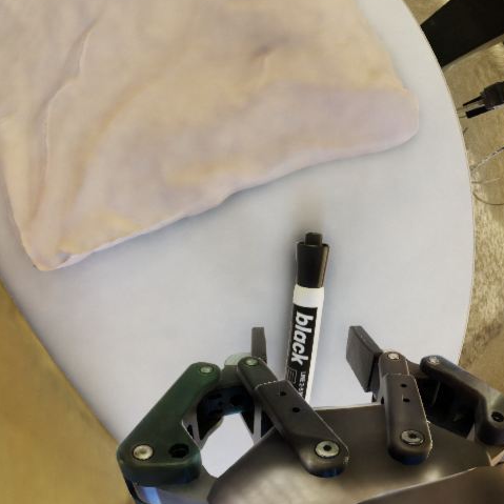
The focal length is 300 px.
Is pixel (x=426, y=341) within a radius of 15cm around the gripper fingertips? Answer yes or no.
yes
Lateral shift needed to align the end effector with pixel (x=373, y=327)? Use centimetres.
4.9cm to the right
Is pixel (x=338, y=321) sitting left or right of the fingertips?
right
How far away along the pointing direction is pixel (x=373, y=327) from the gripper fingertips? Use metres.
0.018m
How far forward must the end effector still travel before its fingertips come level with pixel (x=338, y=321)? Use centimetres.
1.8cm
